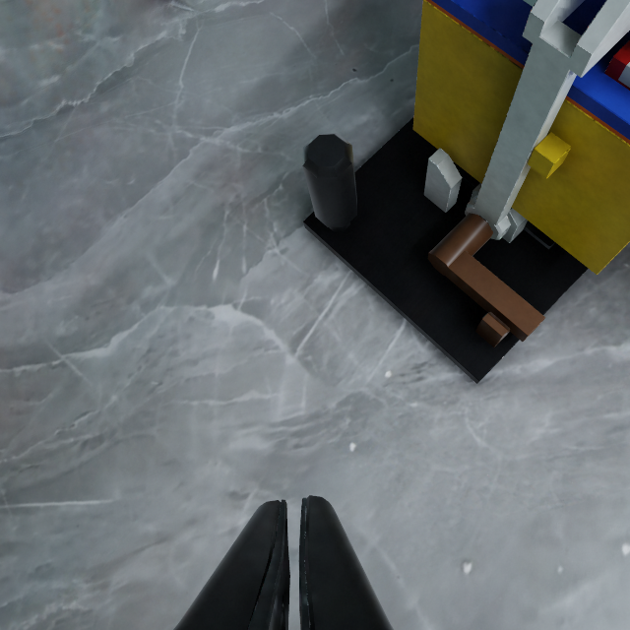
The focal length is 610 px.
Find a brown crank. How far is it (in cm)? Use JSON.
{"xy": [514, 307], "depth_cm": 27.5}
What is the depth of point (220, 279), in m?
0.328
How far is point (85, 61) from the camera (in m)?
0.378
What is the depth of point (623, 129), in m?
0.192
